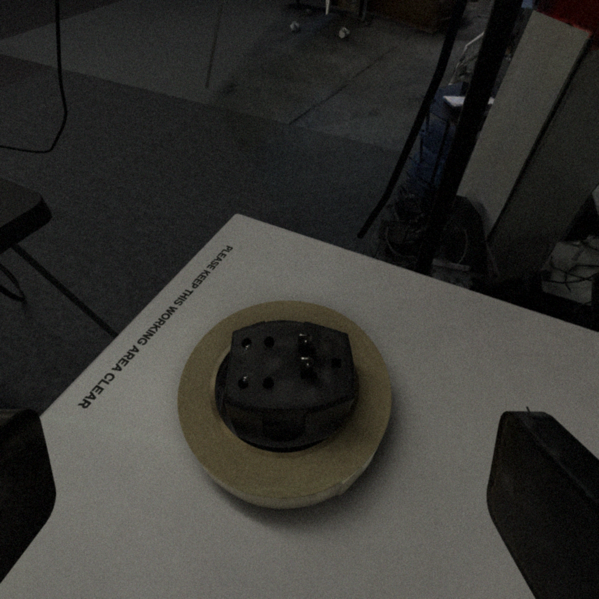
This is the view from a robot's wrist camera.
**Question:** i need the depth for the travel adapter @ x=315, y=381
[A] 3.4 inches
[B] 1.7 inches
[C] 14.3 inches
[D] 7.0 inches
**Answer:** D

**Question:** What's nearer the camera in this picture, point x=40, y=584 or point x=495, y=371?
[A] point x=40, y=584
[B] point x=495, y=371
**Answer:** A

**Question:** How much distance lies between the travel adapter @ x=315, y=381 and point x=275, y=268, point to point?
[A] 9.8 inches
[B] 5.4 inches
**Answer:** B

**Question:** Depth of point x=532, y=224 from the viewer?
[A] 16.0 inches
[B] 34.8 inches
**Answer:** B

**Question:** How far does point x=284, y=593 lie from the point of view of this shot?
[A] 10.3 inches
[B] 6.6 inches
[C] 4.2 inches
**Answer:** B

